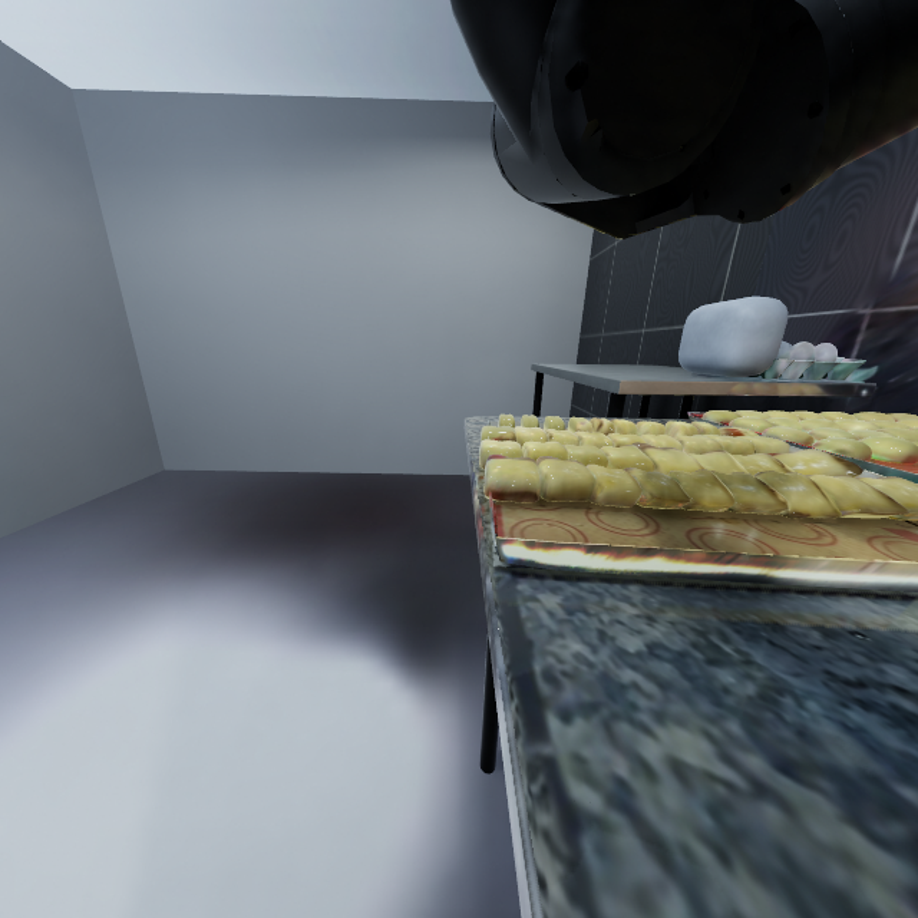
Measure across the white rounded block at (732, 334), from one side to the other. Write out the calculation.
True size ~ 14.7 cm
Opposite edges: (732, 300), (732, 377)
Apparent size = 377 - 300 = 77 px
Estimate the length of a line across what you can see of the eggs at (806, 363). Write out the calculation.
True size ~ 7.6 cm
Opposite edges: (806, 343), (806, 380)
Apparent size = 380 - 343 = 37 px
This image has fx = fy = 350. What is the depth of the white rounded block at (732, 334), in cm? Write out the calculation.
Depth = focal length * true size / apparent size = 350 * 14.7 / 77 = 66.8 cm
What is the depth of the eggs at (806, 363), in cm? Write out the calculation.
Depth = focal length * true size / apparent size = 350 * 7.6 / 37 = 71.9 cm
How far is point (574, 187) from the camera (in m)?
0.15
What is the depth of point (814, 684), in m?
0.13
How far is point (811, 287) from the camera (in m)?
0.81
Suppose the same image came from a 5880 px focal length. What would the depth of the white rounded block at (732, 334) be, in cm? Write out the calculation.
Depth = focal length * true size / apparent size = 5880 * 14.7 / 77 = 1122.5 cm
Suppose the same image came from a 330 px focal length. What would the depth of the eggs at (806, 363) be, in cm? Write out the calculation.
Depth = focal length * true size / apparent size = 330 * 7.6 / 37 = 67.8 cm
